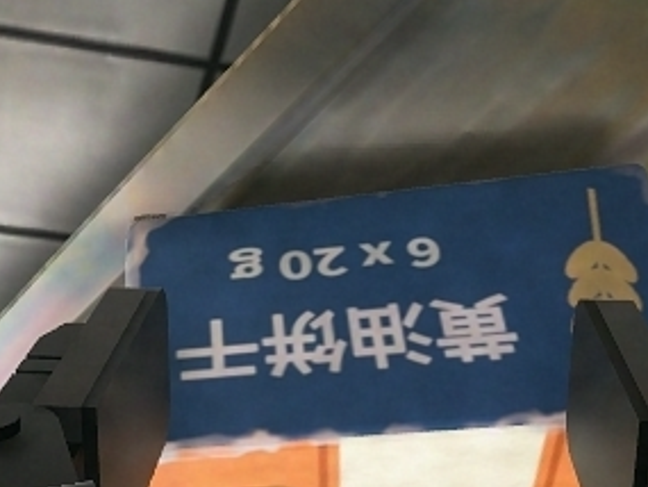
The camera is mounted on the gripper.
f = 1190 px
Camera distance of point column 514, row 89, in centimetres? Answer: 20.5
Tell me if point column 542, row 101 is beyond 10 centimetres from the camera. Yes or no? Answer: yes
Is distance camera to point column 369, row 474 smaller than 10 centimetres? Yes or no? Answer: no
